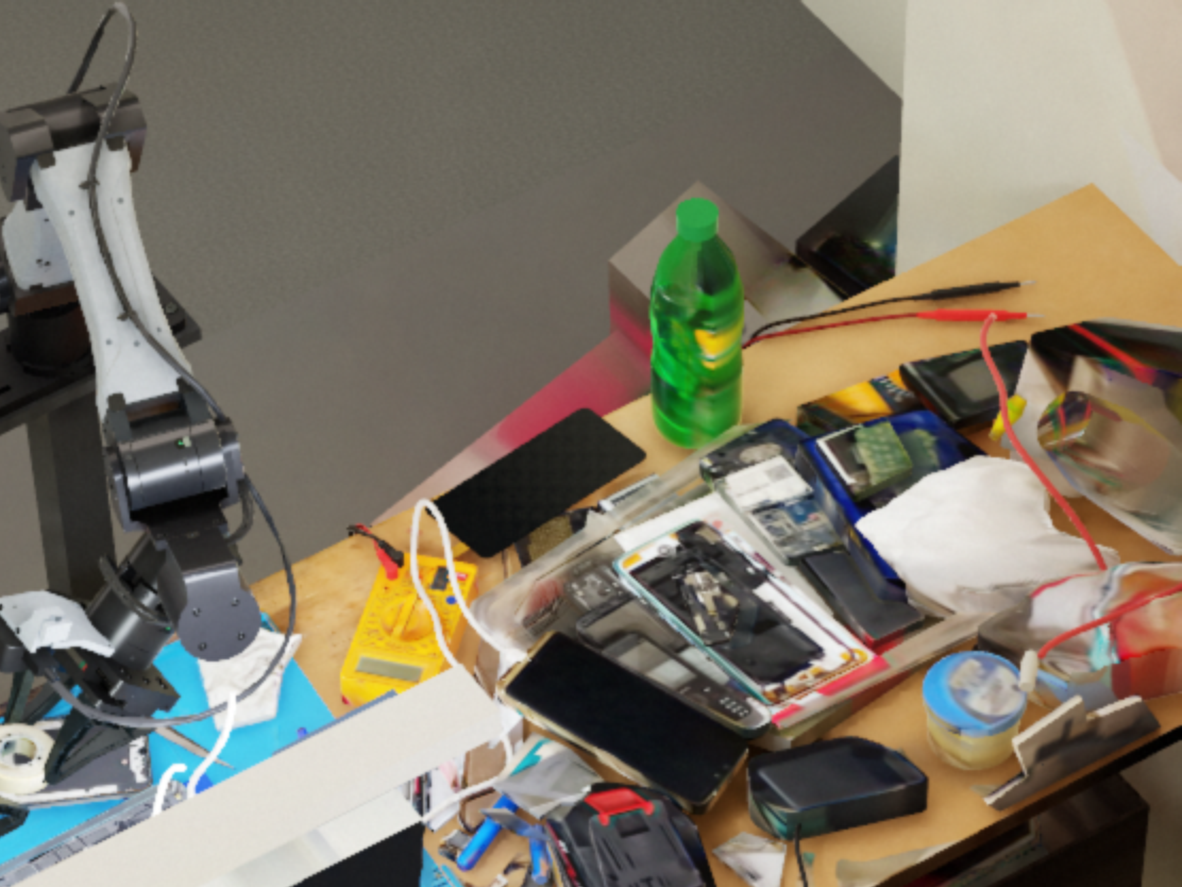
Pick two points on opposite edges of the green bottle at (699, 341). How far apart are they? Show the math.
Physical size ≈ 6.4 cm
Edges: (653, 341), (741, 341)
Apparent size = 741 − 653 = 88 px
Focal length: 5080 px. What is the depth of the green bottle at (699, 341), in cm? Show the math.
Depth = focal length × physical size ÷ apparent size = 5080 × 6.4 ÷ 88 = 369.5 cm
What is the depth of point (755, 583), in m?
3.58
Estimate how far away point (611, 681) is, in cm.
350.9
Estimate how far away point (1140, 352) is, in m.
3.58
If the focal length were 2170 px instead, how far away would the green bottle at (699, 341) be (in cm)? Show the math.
Depth = focal length × physical size ÷ apparent size = 2170 × 6.4 ÷ 88 = 157.8 cm
